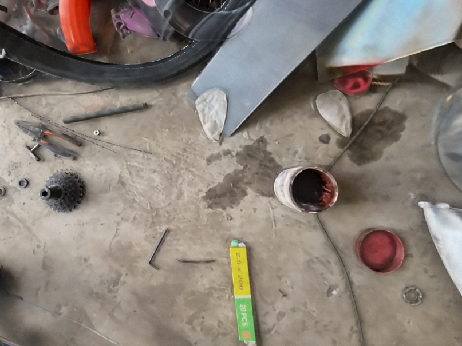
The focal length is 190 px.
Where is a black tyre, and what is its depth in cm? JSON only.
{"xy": [31, 54], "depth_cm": 39.1}
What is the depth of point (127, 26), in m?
0.52
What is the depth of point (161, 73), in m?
0.47
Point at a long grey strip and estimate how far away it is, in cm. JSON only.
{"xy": [276, 19], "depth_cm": 39.2}
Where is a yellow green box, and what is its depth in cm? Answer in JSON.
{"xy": [244, 281], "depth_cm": 44.8}
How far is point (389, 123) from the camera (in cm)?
48.2
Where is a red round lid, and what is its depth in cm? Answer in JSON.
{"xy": [372, 249], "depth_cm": 45.5}
